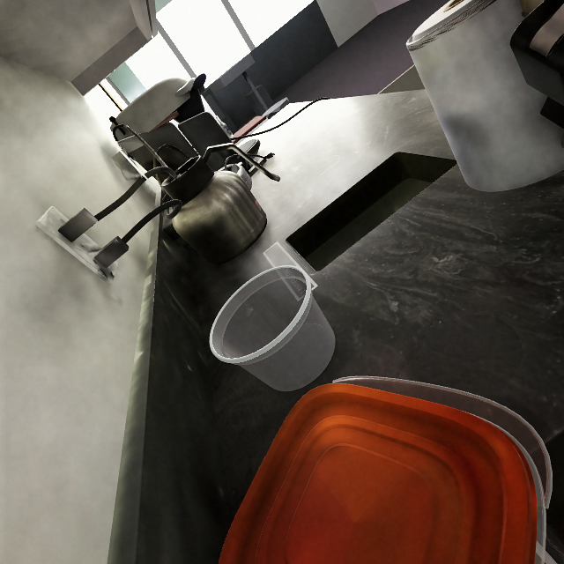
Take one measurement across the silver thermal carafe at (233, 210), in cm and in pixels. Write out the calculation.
Actual size ≈ 16.7 cm
Edges: (190, 167), (259, 236)
Size in the image = √((259 - 190)² + (236 - 167)²) = 98 px
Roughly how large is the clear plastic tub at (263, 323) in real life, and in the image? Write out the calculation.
Actual size ≈ 12.6 cm
Edges: (229, 297), (332, 352)
Size in the image = √((332 - 229)² + (352 - 297)²) = 117 px
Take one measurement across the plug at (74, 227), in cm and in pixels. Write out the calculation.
Actual size ≈ 3.8 cm
Edges: (64, 236), (91, 214)
Size in the image = √((91 - 64)² + (236 - 214)²) = 35 px
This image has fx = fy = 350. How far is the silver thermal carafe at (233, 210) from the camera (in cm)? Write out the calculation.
Depth = focal length · actual size / size in the image = 350 · 16.7 / 98 = 59.6 cm
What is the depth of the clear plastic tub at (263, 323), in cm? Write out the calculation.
Depth = focal length · actual size / size in the image = 350 · 12.6 / 117 = 37.7 cm
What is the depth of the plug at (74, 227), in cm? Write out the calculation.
Depth = focal length · actual size / size in the image = 350 · 3.8 / 35 = 38.0 cm
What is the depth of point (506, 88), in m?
0.23
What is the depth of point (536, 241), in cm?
30.1
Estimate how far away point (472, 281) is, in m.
0.31
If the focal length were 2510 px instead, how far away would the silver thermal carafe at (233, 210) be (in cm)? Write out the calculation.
Depth = focal length · actual size / size in the image = 2510 · 16.7 / 98 = 427.7 cm
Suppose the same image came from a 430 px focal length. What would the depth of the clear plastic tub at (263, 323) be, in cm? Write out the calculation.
Depth = focal length · actual size / size in the image = 430 · 12.6 / 117 = 46.3 cm
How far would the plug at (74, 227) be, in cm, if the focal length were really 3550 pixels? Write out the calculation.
Depth = focal length · actual size / size in the image = 3550 · 3.8 / 35 = 385.4 cm
